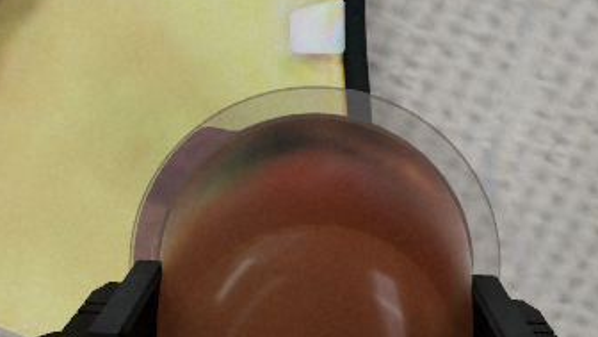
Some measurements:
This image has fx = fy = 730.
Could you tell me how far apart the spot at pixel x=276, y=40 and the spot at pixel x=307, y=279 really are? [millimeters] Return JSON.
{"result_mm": 161}
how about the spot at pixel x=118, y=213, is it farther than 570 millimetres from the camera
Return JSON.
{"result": false}
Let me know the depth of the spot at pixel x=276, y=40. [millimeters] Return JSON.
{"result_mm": 272}
